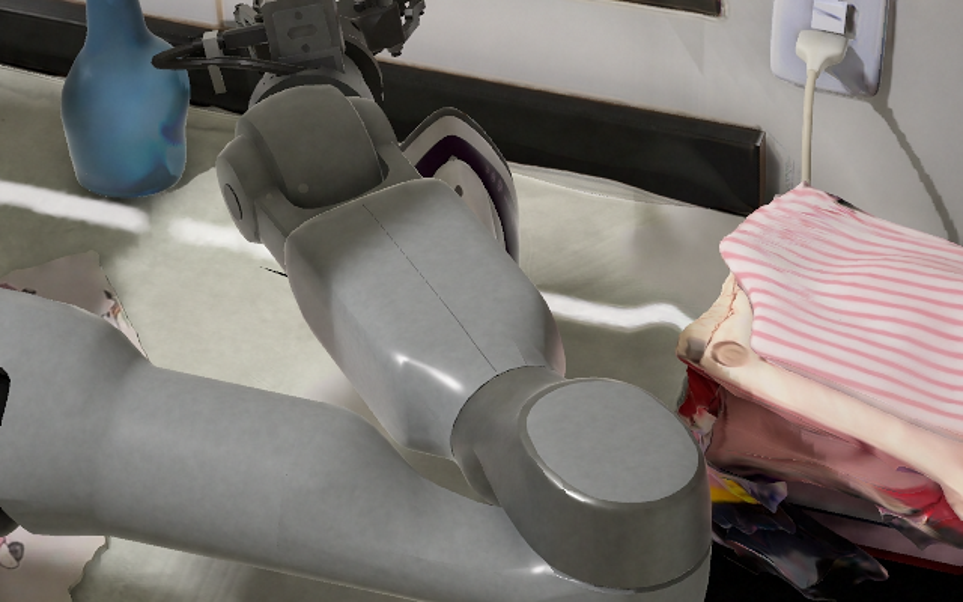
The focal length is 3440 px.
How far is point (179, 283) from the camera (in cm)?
248.9
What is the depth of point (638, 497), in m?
1.627
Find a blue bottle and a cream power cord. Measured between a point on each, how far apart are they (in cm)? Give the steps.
Blue bottle: pixel (131, 106), depth ≈ 250.0 cm
Cream power cord: pixel (834, 50), depth ≈ 239.1 cm
Gap in the image plane ≈ 50.0 cm
Depth gap = 250.0 − 239.1 = 10.9 cm
Distance = √(gap in the image plane² + depth gap²) = √(50.0² + 10.9²) = 51.2 cm
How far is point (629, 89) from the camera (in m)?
2.508
